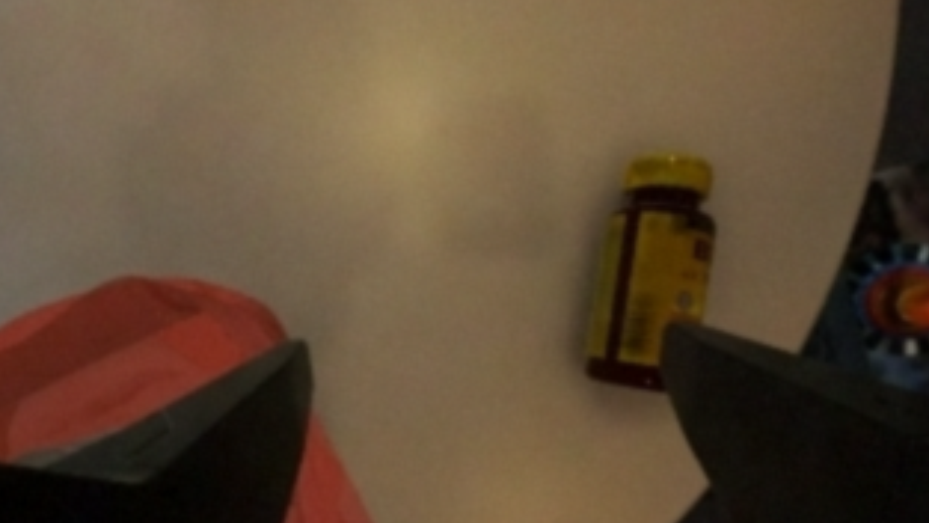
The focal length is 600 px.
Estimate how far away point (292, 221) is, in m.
0.322
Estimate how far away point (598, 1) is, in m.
0.317
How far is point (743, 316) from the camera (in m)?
0.312
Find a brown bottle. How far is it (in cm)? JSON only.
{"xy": [639, 277], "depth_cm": 26.9}
